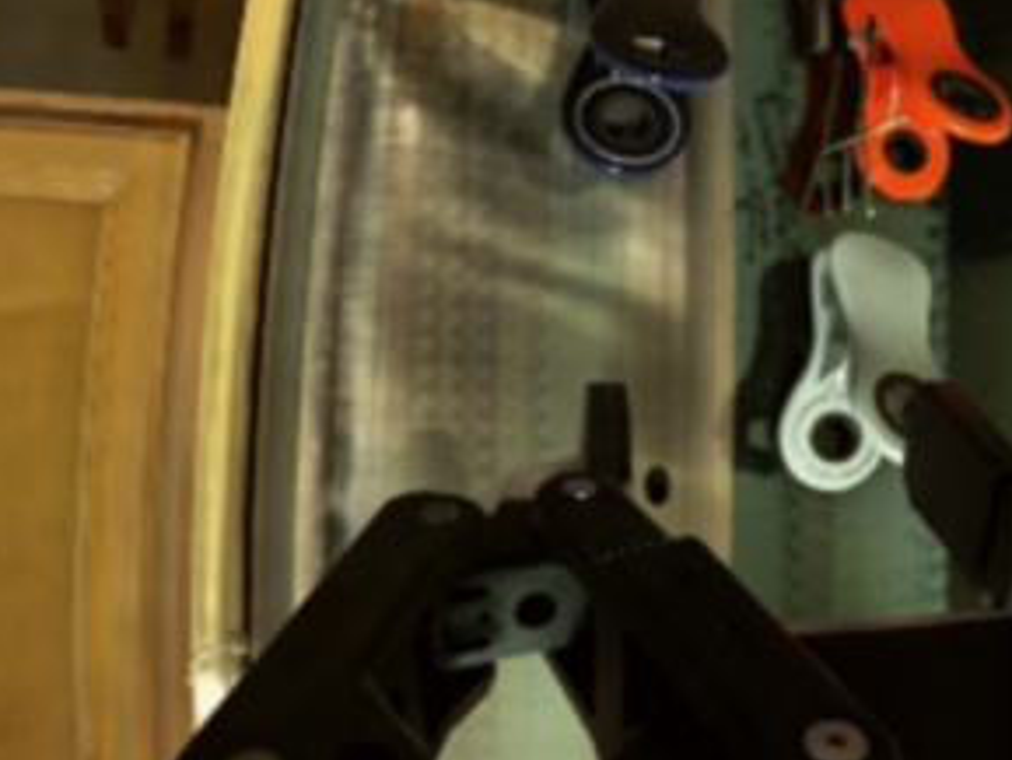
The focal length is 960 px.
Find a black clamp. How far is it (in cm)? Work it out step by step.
Pixel: (628, 40)
Endpoints: (585, 45), (729, 66)
Size in pixels = √((729 − 585)² + (66 − 45)²) = 146 px
True size ≈ 3.3 cm
Depth = focal length × true size ÷ size in pixels = 960 × 3.3 ÷ 146 = 21.7 cm
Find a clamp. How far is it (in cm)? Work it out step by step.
Pixel: (849, 351)
Endpoints: (841, 490), (891, 241)
Size in pixels = √((891 − 841)² + (490 − 241)²) = 254 px
True size ≈ 6.8 cm
Depth = focal length × true size ÷ size in pixels = 960 × 6.8 ÷ 254 = 25.7 cm
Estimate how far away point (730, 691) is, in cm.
7.9
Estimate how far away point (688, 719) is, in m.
0.087
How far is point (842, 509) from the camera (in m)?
0.258
